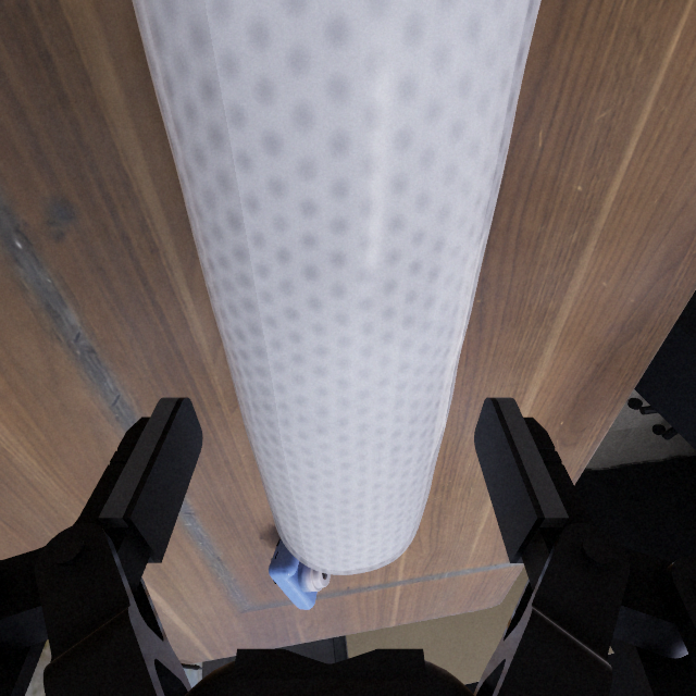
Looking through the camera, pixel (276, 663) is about 6.3 centimeters away.
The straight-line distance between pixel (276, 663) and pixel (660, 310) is 38.7 centimeters.
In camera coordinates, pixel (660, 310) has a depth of 32.5 centimeters.
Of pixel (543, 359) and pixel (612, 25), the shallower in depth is pixel (612, 25).
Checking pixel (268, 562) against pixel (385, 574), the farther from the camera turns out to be pixel (385, 574).
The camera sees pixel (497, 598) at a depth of 75.0 centimeters.
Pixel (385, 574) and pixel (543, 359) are 43.5 centimeters apart.
